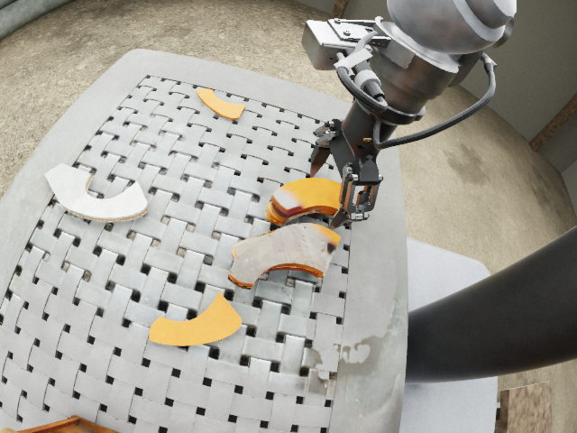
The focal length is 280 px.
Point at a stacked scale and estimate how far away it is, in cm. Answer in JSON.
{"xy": [308, 242], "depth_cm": 31.1}
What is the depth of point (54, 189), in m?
0.28
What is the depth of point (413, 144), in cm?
120.0
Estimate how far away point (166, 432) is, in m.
0.21
